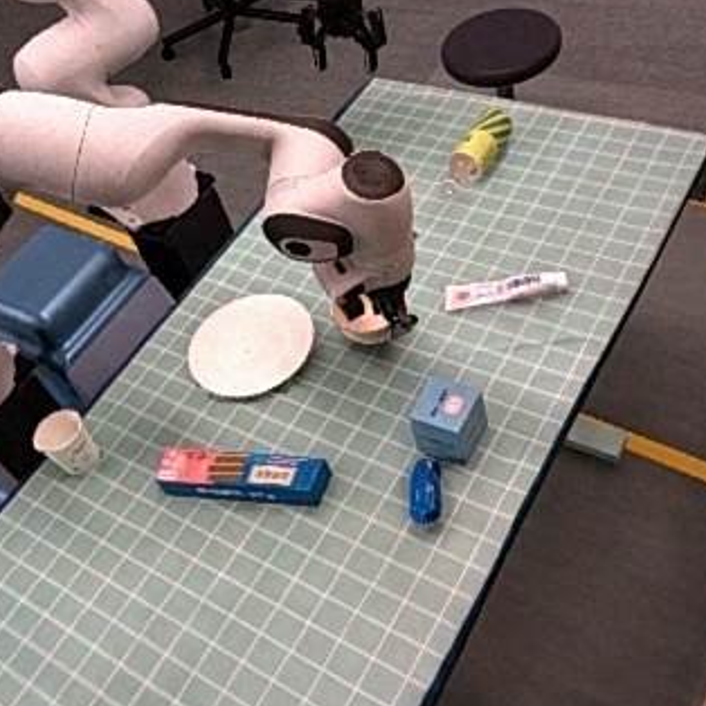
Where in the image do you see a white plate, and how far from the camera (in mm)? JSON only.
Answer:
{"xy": [223, 347], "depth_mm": 1368}

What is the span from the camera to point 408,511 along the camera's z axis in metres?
1.120

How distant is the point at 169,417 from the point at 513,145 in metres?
0.776

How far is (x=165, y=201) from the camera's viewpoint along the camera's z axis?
1.586 metres

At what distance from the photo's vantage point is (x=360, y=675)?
0.999 metres

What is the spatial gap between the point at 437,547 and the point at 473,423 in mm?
166

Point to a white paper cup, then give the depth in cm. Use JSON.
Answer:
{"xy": [61, 432], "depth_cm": 128.1}

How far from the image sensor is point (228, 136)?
1014 millimetres

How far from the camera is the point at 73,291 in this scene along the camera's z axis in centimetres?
151.8

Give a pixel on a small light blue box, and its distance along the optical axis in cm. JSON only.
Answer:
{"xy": [448, 426], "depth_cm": 109.0}

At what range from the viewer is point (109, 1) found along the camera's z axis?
135.5 centimetres

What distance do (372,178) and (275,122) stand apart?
0.546 feet

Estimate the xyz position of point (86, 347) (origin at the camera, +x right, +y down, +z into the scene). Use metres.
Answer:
(-0.481, -0.011, 1.534)

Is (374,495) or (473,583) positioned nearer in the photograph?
(473,583)

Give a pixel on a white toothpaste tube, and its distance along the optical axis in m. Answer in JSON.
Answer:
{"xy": [500, 293], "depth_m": 1.299}

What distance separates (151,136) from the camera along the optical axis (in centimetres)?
94.2

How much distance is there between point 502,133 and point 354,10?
0.346m

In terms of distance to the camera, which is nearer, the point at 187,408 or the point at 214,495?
the point at 214,495

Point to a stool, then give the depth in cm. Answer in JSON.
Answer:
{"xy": [482, 59], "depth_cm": 220.3}

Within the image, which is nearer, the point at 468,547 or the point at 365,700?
the point at 365,700

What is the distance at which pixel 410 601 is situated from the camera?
104.3 cm

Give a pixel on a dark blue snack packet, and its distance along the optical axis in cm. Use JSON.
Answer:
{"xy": [432, 507], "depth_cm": 107.4}

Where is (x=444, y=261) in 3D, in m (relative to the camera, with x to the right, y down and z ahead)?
(0.148, -0.149, 1.388)
